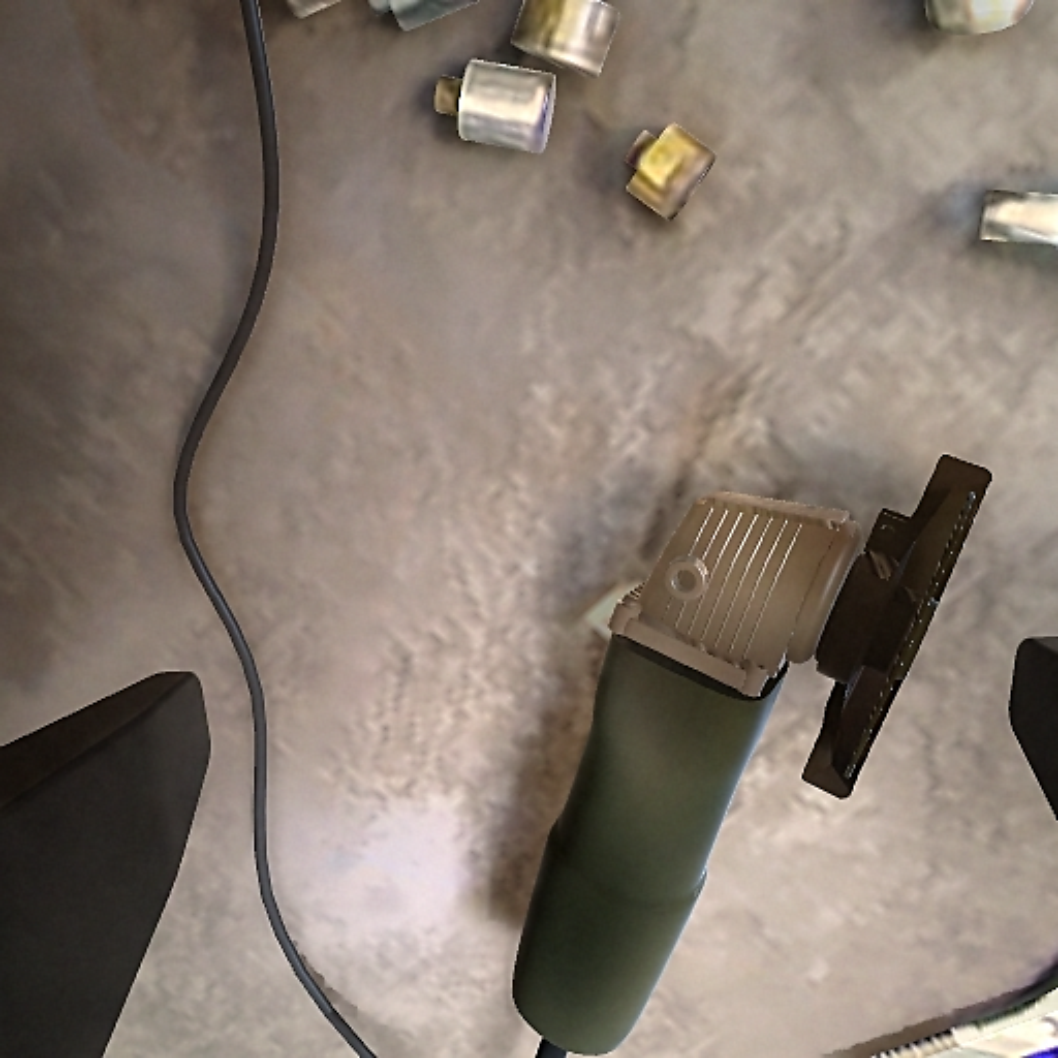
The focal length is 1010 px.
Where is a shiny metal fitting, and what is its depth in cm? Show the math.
Pixel: (1038, 224)
Opposite edges: (1017, 241), (1023, 192)
Size in pixels = sqrt((1023 - 1017)^2 + (241 - 192)^2) = 49 px
Real size: about 1.6 cm
Distance from the camera = focal length * real size / size in pixels = 1010 * 1.6 / 49 = 33.0 cm
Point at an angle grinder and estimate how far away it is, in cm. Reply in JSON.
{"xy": [639, 755], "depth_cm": 36.8}
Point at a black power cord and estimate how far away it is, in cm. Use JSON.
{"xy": [184, 457], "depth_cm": 41.0}
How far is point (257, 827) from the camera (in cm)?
46.5
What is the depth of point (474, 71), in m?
0.34
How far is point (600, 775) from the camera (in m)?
0.38
